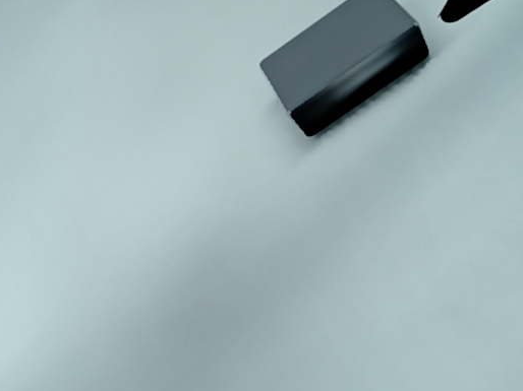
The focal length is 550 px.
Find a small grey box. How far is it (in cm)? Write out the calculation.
Position in the image: (332, 70)
Edges: (279, 102), (408, 13)
Span in the image = sqrt((408 - 279)^2 + (102 - 13)^2) = 157 px
True span ≈ 9.8 cm
Distance = focal length * true span / span in the image = 550 * 9.8 / 157 = 34.3 cm
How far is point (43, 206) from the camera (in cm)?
45.8
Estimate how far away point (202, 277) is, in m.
0.35
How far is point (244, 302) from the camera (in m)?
0.33
